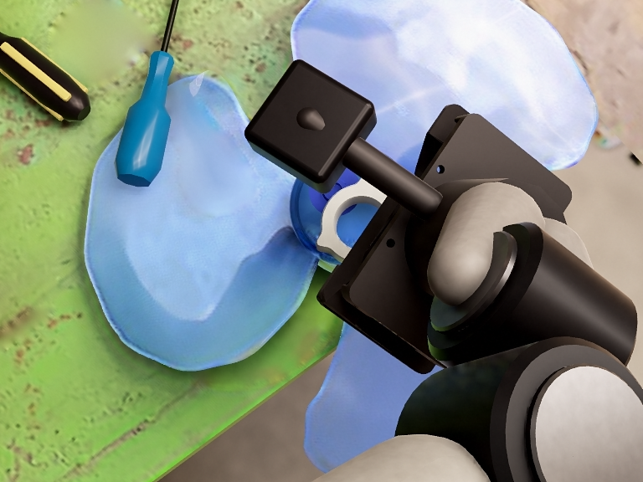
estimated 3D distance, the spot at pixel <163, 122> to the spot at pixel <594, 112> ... 28 centimeters
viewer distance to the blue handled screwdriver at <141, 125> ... 63 centimeters
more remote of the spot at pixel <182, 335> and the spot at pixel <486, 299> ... the spot at pixel <182, 335>
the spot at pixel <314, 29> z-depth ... 64 centimeters
